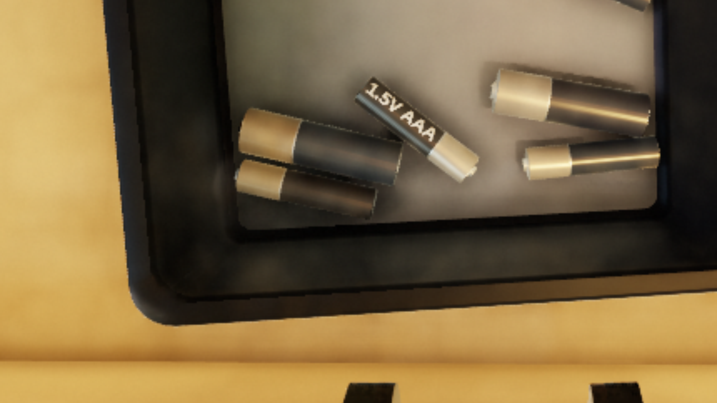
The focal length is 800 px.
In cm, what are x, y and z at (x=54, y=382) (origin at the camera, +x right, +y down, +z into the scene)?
(-8.8, 5.4, 25.9)

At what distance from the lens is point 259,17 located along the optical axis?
0.258 m

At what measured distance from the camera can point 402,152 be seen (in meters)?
0.258

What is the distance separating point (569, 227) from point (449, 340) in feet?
0.182

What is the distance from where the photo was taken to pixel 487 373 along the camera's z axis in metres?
0.256

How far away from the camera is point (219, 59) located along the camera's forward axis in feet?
0.852

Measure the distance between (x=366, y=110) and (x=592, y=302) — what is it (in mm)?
98

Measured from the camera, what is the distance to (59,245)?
0.275 meters

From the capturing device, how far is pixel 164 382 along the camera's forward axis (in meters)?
0.256

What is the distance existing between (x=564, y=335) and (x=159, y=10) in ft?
0.522

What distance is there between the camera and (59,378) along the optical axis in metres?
0.262

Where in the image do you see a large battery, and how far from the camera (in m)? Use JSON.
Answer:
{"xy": [527, 102], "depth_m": 0.239}

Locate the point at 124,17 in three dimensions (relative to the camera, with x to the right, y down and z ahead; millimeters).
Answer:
(-57, -46, 215)

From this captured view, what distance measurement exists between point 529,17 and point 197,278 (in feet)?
0.417

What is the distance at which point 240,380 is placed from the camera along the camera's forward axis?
10.07 inches
